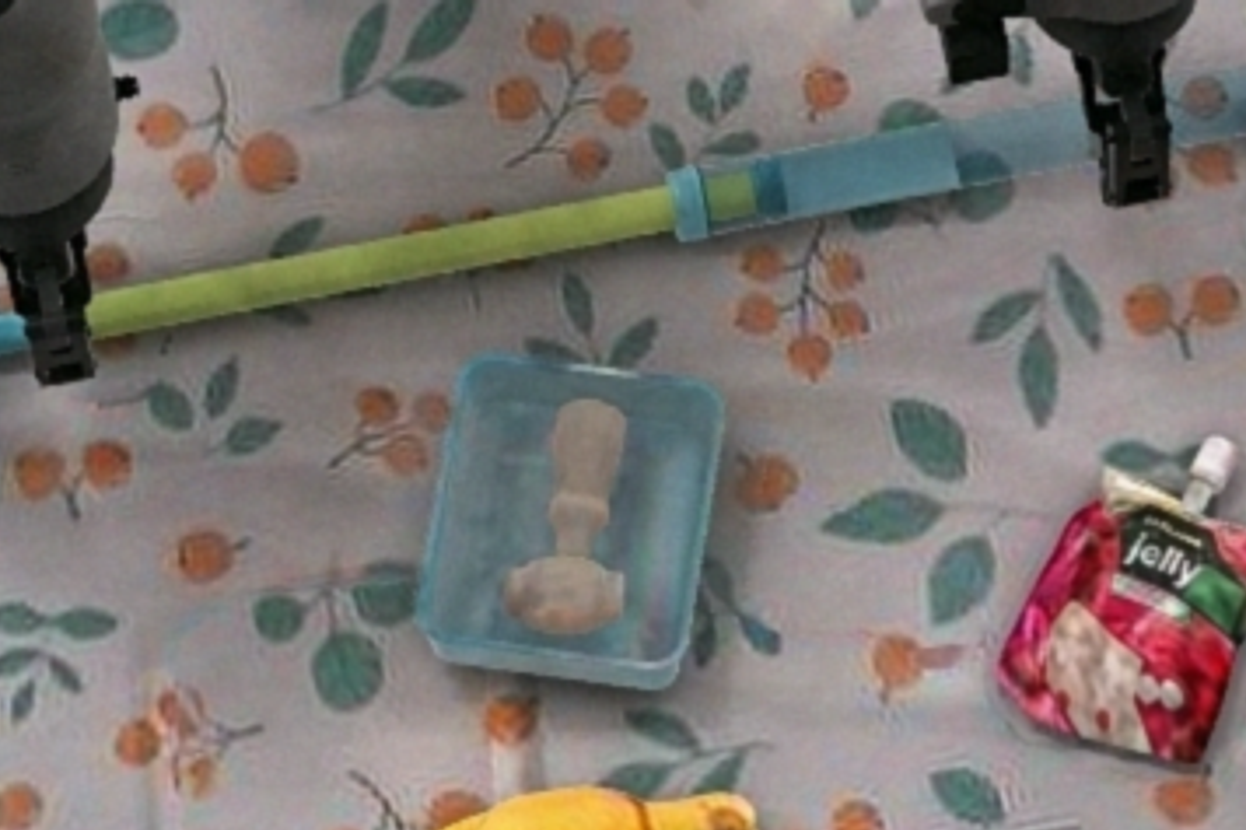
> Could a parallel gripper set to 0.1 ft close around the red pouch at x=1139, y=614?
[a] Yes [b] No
[b] No
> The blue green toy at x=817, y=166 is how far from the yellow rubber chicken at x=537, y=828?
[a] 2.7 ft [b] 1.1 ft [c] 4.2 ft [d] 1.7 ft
[b] 1.1 ft
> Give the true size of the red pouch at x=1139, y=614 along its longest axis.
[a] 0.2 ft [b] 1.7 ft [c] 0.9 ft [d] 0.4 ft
[d] 0.4 ft
